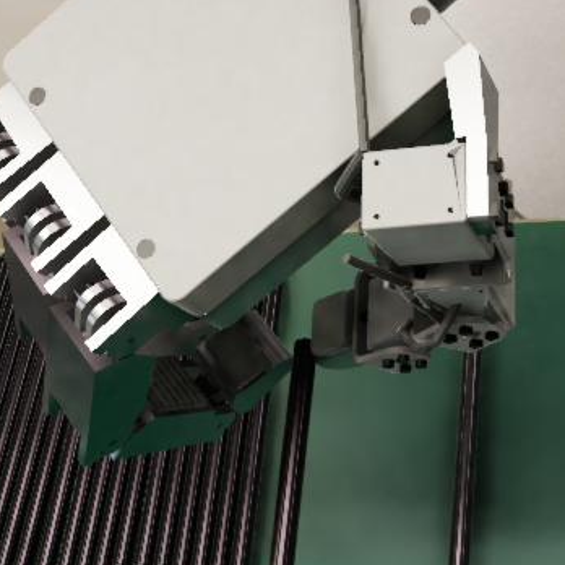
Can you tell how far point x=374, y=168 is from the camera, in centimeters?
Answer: 32.9 cm.
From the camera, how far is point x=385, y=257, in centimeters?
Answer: 35.5 cm.
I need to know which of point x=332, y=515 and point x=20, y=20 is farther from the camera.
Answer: Point x=20, y=20.
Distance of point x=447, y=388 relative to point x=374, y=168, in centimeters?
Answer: 22.8 cm.
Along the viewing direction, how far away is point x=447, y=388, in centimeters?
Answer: 54.1 cm.
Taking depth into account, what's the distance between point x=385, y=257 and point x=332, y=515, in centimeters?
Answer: 19.5 cm.
